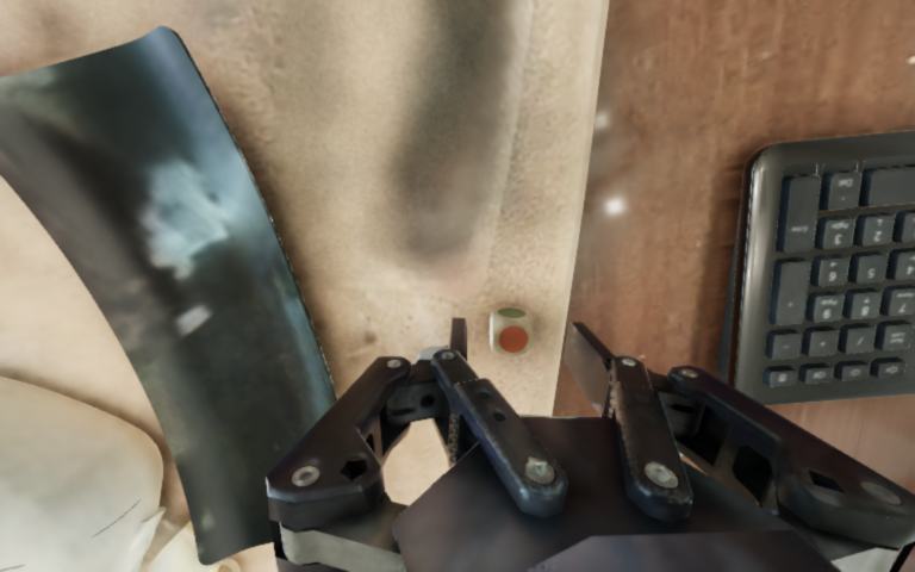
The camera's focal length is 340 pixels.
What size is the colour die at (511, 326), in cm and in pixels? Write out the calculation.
Actual size ≈ 2.8 cm
Opposite edges: (511, 306), (511, 357)
Size in the image = 357 - 306 = 51 px
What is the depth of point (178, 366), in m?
0.190
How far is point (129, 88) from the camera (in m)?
0.142
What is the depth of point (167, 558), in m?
0.200
